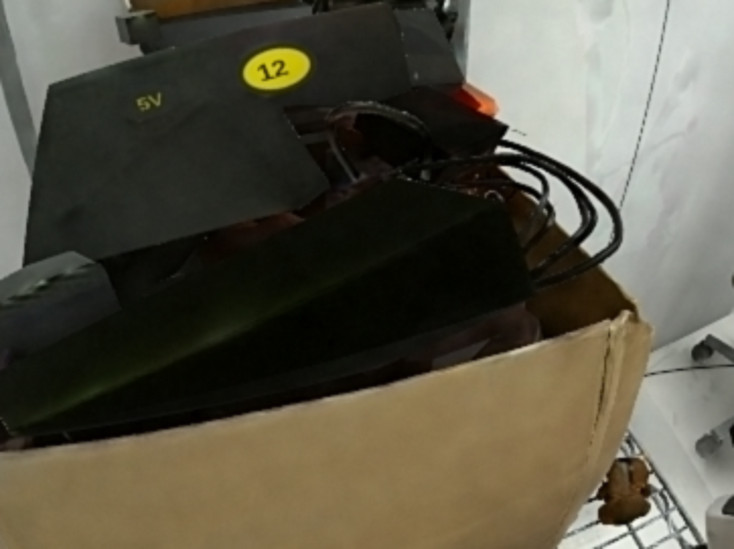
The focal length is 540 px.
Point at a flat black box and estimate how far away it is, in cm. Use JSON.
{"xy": [142, 132], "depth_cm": 29.2}
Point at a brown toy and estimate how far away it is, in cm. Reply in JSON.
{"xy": [623, 499], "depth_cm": 33.0}
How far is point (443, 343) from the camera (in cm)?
29.5
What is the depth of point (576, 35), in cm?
70.2
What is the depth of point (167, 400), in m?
0.19
